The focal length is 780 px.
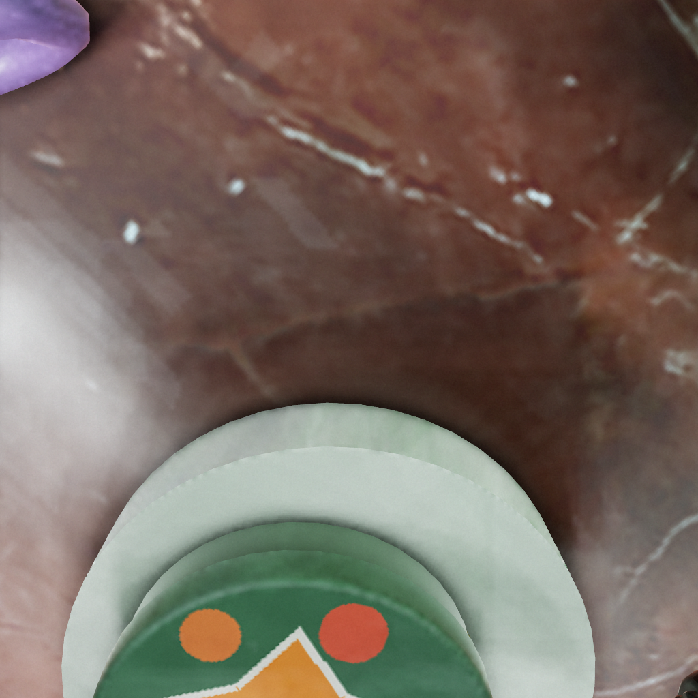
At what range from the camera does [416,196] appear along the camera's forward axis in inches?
4.01

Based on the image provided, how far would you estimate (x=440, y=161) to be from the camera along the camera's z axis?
0.100 metres

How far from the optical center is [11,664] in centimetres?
12.2

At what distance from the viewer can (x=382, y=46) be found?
0.096 metres

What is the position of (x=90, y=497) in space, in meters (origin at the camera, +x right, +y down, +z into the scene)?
(-0.038, 0.022, 0.114)

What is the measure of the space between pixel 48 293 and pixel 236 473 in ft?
0.119

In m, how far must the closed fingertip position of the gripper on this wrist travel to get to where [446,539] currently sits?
0.028

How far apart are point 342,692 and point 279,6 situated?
3.17 inches

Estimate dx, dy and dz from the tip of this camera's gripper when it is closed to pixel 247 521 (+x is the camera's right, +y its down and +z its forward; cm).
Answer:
(-1.0, -2.6, 0.2)

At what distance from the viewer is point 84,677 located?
0.343ft

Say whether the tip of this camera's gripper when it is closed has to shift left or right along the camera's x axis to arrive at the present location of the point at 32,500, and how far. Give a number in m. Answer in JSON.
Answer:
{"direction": "left", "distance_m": 0.044}

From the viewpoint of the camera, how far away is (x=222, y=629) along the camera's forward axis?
0.275 feet

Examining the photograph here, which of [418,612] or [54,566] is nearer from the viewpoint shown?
[418,612]

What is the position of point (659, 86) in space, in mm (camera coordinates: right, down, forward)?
(39, -33, 98)

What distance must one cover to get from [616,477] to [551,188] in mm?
43

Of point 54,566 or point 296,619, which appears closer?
point 296,619

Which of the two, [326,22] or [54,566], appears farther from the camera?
[54,566]

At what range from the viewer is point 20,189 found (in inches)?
3.97

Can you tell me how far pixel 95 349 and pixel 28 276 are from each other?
0.042 ft

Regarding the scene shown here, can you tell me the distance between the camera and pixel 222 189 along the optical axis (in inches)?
3.98

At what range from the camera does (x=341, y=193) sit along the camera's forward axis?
102 mm

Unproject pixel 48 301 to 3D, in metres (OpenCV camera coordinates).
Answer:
(-0.041, -0.006, 0.105)

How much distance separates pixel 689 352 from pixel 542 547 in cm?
3.5
